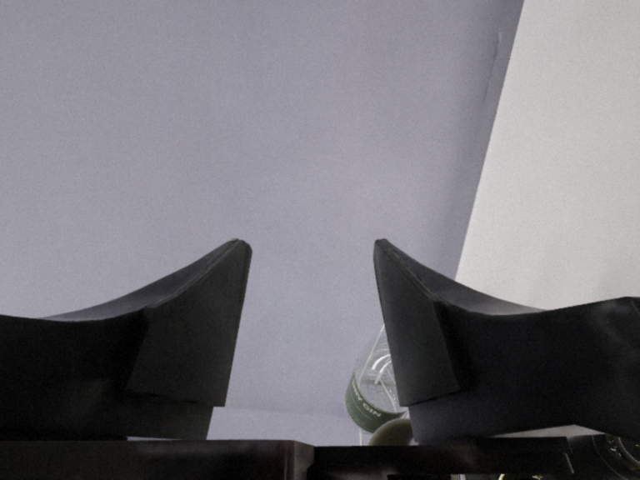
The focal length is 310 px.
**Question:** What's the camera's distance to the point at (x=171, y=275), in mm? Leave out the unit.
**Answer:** 96

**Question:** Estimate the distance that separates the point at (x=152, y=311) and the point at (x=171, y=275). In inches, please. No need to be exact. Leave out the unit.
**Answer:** 1

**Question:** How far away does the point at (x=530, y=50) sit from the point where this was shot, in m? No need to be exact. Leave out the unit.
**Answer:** 0.38

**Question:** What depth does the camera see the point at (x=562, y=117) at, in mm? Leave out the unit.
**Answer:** 322

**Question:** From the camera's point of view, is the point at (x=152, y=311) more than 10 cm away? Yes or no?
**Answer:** No

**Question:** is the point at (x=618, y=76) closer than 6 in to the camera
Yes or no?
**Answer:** No

